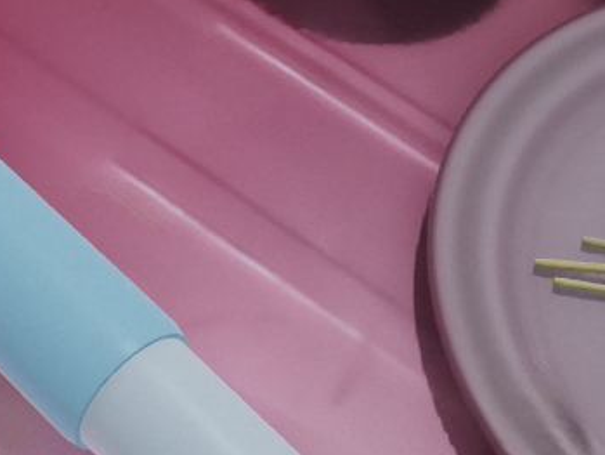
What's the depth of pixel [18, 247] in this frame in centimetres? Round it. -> Depth: 26 cm.
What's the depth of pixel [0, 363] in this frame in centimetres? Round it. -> Depth: 26 cm.
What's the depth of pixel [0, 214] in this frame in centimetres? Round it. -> Depth: 26 cm.
